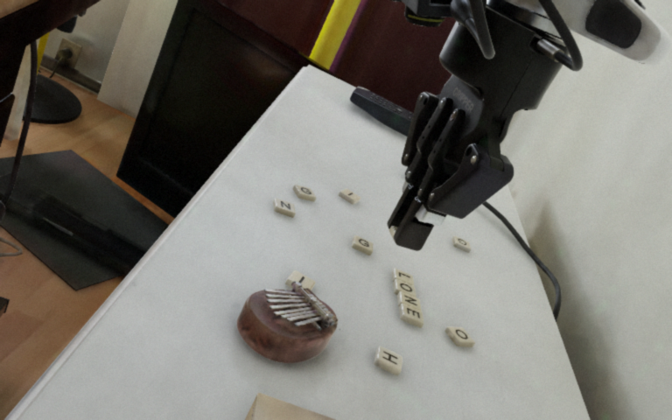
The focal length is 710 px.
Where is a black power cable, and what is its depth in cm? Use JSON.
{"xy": [495, 211], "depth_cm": 87.9}
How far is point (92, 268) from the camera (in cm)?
149.3
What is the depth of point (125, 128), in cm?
217.6
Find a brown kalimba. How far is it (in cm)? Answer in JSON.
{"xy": [283, 339], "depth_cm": 43.5}
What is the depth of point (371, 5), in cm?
205.0
